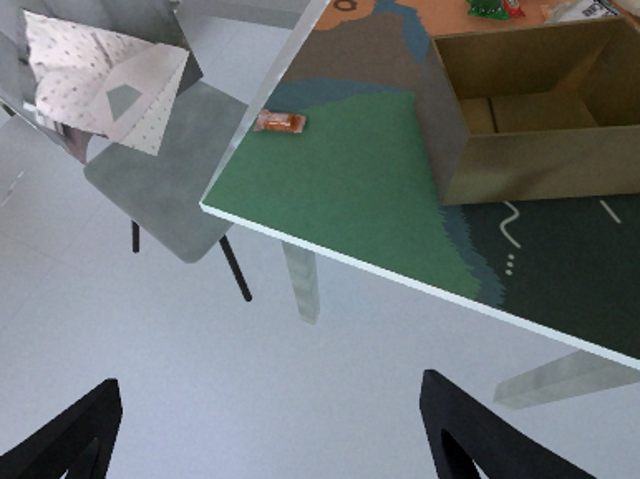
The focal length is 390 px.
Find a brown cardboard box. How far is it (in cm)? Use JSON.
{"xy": [552, 145], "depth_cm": 32.6}
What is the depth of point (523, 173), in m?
0.358
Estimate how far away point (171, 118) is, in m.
1.032
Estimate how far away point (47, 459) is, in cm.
8.0
